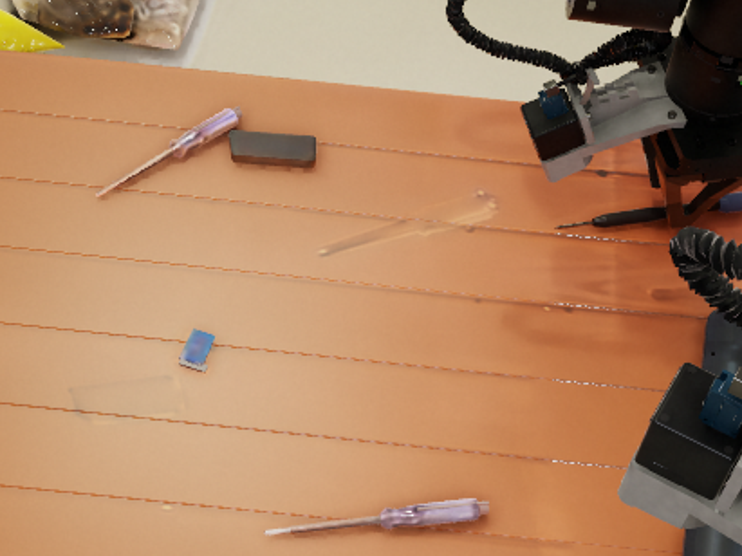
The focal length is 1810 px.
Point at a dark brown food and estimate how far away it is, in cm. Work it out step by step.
Location: (107, 8)
Edge pixels: (38, 4), (133, 4)
Span in pixels = 133 − 38 = 95 px
Physical span ≈ 9.6 cm
Distance from the camera = focal length × physical span / span in pixels = 1810 × 9.6 / 95 = 182.9 cm
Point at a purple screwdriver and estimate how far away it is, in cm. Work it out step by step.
Location: (454, 515)
Edge pixels: (264, 533), (489, 507)
Span in pixels = √((489 − 264)² + (533 − 507)²) = 226 px
Physical span ≈ 13.1 cm
Distance from the camera = focal length × physical span / span in pixels = 1810 × 13.1 / 226 = 104.9 cm
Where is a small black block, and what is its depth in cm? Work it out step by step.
Location: (255, 152)
Edge pixels: (229, 146), (315, 152)
Span in pixels = √((315 − 229)² + (152 − 146)²) = 86 px
Physical span ≈ 5.7 cm
Distance from the camera = focal length × physical span / span in pixels = 1810 × 5.7 / 86 = 120.0 cm
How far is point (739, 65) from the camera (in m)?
1.043
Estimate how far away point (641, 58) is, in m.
1.112
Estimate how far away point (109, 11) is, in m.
1.838
